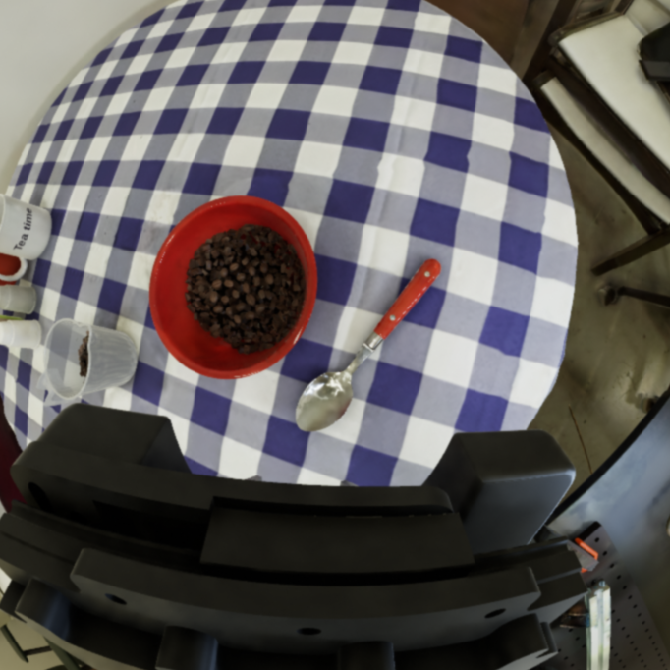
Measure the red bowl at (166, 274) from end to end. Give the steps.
Real span ~ 16.2 cm
Edges: (233, 195), (233, 379)
Span in the image = 379 - 195 = 184 px
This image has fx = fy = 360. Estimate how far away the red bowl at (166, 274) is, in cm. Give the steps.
Distance from the camera = focal length * real span / span in the image = 360 * 16.2 / 184 = 31.7 cm
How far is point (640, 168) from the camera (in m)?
0.512
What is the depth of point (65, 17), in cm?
41.2
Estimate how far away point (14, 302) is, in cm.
39.9
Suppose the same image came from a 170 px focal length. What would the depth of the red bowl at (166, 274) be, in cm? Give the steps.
Distance from the camera = focal length * real span / span in the image = 170 * 16.2 / 184 = 15.0 cm
